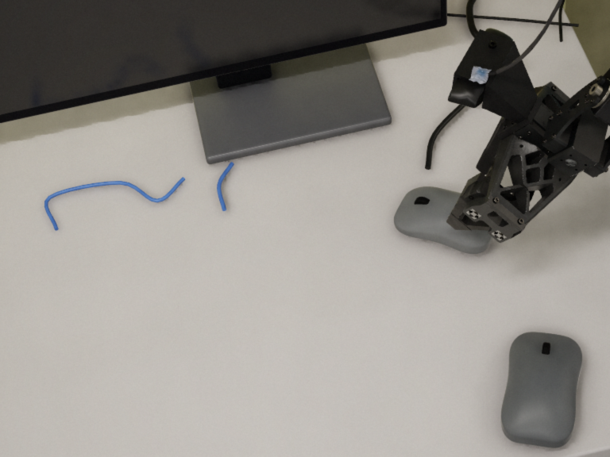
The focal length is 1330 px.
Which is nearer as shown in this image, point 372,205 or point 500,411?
point 500,411

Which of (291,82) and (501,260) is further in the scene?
(291,82)

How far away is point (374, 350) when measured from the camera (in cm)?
123.5

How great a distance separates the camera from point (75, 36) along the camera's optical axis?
51.33 inches

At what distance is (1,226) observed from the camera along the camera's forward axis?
4.483ft

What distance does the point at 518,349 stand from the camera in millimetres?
1193

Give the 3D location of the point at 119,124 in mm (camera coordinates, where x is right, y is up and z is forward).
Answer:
(-200, 113, 1437)

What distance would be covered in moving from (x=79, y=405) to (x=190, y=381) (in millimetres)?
105

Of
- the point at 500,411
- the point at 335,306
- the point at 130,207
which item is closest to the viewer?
the point at 500,411

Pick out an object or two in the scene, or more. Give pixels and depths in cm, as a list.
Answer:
- mouse (538, 379): 115.6 cm
- blue cord (175, 186): 137.0 cm

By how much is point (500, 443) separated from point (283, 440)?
7.56 inches

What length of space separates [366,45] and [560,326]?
40.6 cm

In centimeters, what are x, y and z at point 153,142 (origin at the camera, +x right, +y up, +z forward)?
(-16.1, 9.2, 141.7)

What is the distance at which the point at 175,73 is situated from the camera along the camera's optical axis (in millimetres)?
1370

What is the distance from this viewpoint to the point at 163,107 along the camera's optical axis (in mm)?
1446

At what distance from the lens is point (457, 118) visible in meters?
1.40

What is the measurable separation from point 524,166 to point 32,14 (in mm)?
490

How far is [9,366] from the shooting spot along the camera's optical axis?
1262 millimetres
